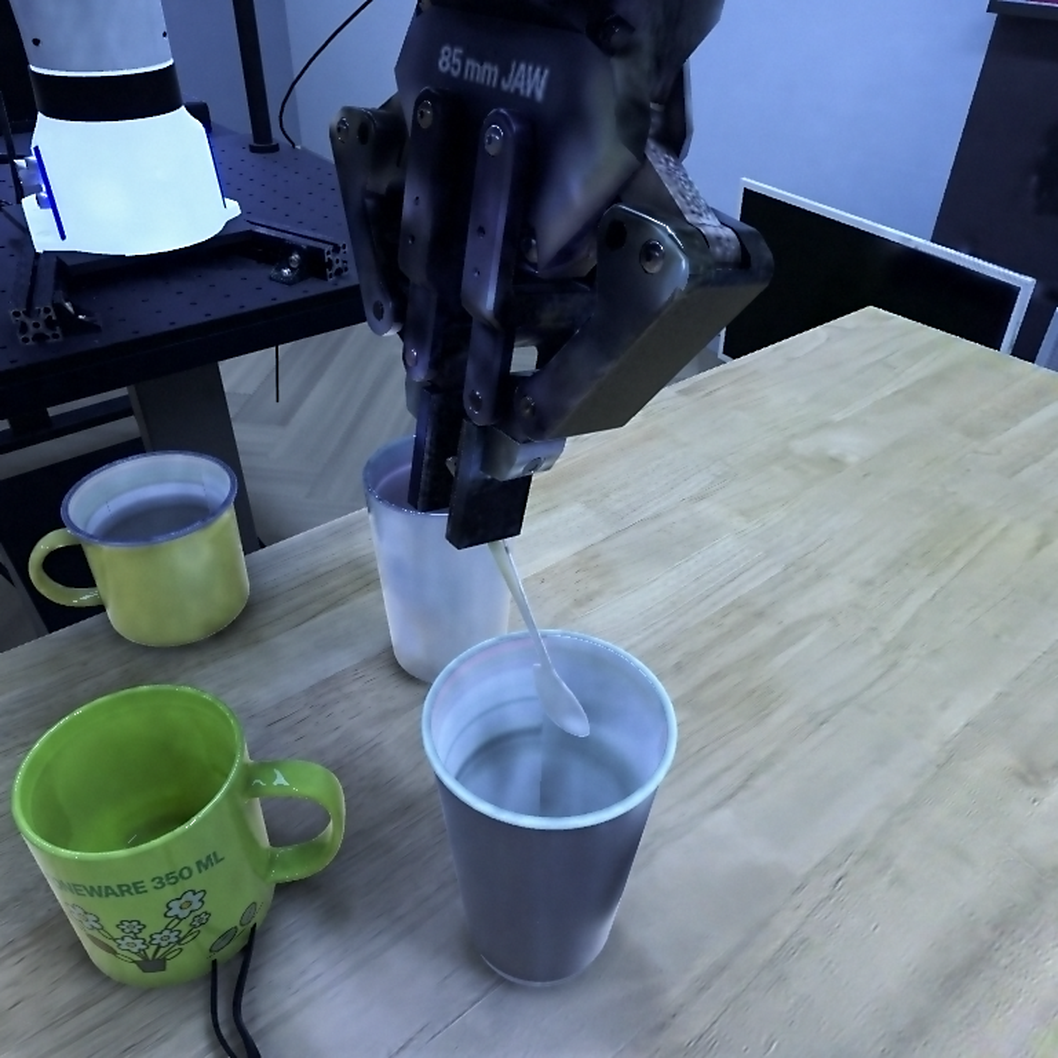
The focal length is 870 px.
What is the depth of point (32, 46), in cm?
68.4
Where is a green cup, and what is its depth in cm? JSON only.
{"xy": [138, 805], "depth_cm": 41.1}
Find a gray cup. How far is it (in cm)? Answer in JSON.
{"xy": [536, 798], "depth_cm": 39.8}
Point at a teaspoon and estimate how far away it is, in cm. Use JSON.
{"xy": [554, 697], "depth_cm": 32.1}
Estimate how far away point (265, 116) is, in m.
1.15
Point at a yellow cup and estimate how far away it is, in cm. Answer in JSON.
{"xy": [126, 526], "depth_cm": 55.2}
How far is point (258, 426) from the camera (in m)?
2.08
